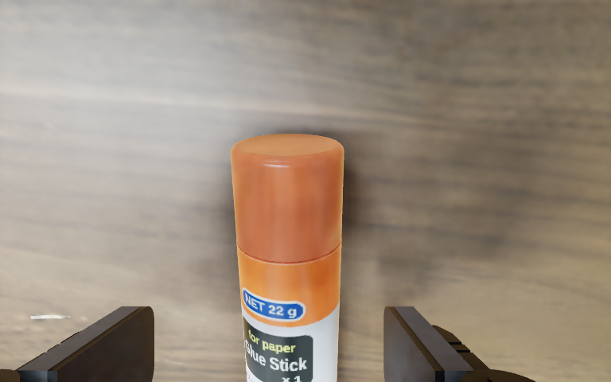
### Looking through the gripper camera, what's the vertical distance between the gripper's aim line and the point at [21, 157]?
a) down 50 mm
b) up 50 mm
b

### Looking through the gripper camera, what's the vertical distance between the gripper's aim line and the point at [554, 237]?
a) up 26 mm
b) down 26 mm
a

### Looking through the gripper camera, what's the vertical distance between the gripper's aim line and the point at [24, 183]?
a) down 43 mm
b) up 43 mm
b

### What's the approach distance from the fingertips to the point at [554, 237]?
16 mm.

